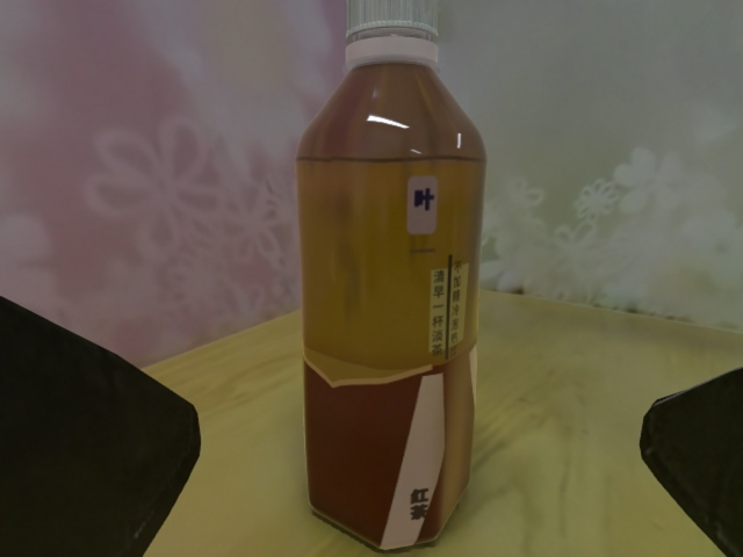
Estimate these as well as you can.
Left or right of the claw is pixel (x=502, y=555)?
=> From what I can see, right.
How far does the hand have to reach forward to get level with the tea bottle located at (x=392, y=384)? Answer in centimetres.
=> Looks like 4.5 centimetres.
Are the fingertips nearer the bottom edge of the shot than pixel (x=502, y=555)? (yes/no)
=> No.
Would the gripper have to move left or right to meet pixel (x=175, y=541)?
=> For pixel (x=175, y=541), it's left.
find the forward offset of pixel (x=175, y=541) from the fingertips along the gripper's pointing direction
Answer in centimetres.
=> 5.1 centimetres in the pointing direction.
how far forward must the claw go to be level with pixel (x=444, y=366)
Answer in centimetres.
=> Around 5.0 centimetres to go.
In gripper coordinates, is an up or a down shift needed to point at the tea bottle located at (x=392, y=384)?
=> It's down.
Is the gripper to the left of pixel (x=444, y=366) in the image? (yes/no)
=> Yes.
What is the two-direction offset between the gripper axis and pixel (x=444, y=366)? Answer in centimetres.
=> Shift 1.5 centimetres to the right and 1.9 centimetres down.
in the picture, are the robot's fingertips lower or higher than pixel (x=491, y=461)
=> The robot's fingertips are higher in the picture.
